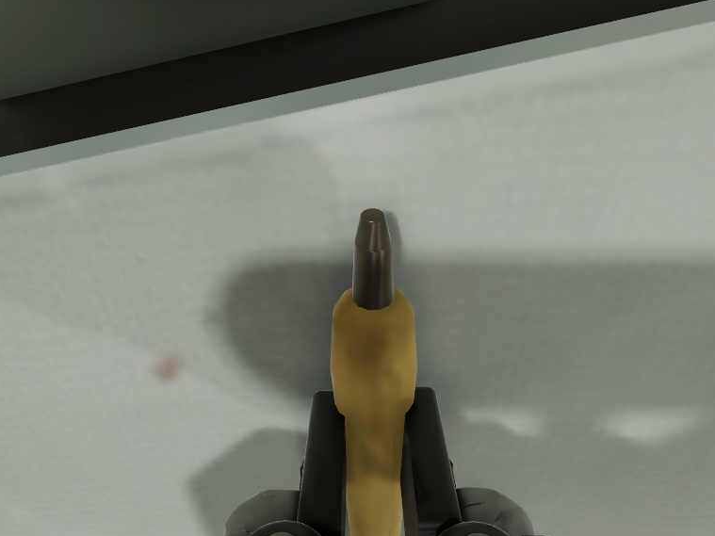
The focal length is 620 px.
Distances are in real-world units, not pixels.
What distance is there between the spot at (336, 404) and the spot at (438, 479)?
2.6cm

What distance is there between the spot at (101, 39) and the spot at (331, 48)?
5.8cm

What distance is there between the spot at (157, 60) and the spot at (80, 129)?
3.4cm

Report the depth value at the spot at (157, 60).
14.8cm

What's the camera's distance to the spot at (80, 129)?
12.2cm

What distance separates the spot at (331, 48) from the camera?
12.8cm

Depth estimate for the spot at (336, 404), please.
11.6cm

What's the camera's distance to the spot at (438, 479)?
9.7cm

